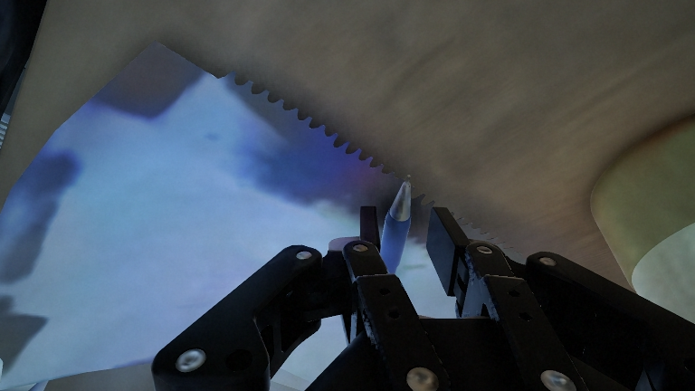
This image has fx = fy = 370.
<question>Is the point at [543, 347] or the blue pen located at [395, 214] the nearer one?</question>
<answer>The point at [543, 347]</answer>
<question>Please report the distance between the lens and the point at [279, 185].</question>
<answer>About 16.6 centimetres</answer>
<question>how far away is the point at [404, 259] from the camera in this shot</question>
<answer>About 21.4 centimetres</answer>
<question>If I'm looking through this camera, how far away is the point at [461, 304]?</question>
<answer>About 12.9 centimetres</answer>
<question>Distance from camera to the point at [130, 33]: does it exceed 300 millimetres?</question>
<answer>No</answer>
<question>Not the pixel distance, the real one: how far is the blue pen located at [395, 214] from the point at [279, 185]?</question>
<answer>About 5.3 centimetres</answer>
